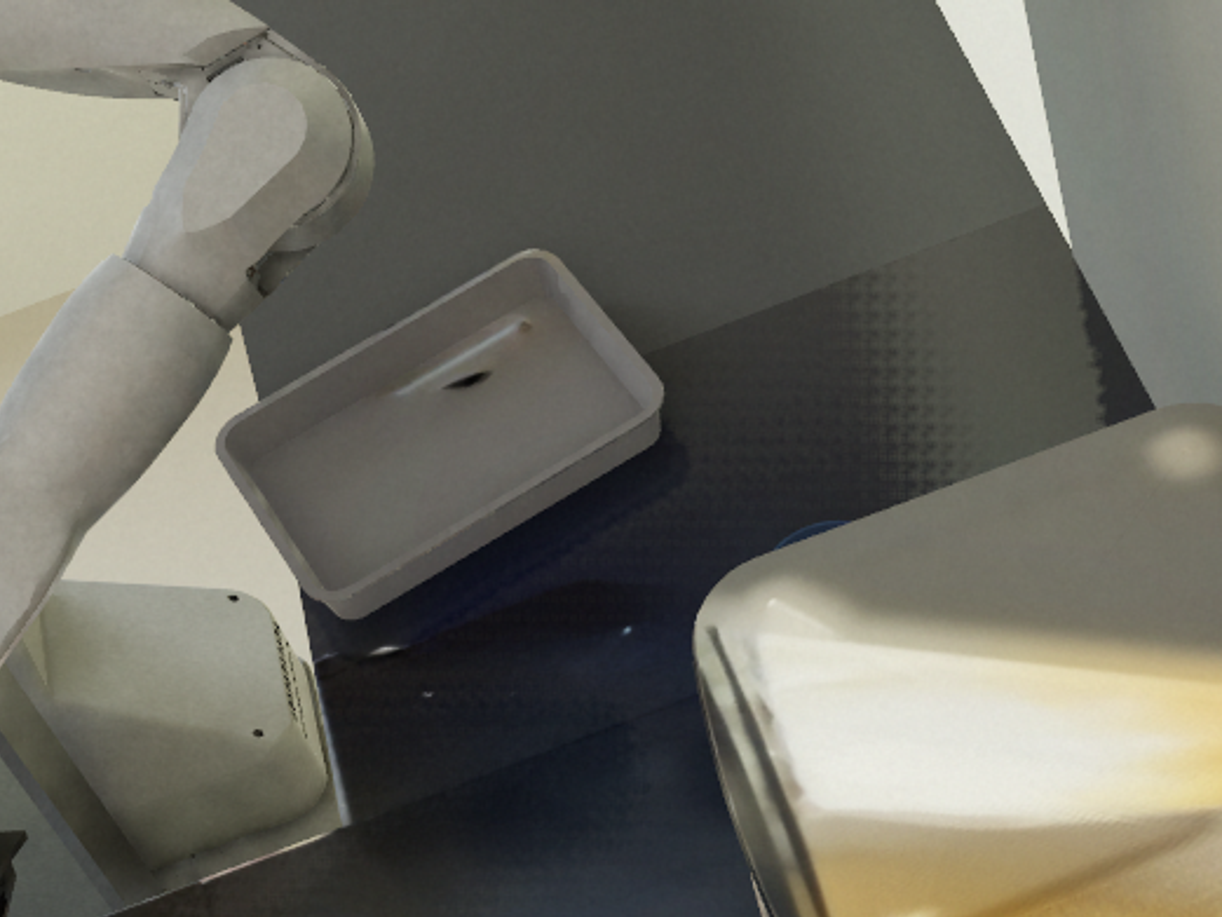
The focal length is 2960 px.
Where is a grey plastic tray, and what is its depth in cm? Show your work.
Pixel: (481, 374)
Edge pixels: (267, 535), (616, 327)
Size in the image = sqrt((616 - 267)^2 + (535 - 327)^2) = 406 px
Actual size ≈ 30.1 cm
Distance = focal length * actual size / size in the image = 2960 * 30.1 / 406 = 219.4 cm
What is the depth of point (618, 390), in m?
2.209
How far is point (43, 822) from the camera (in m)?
2.637
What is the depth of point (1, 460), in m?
1.851
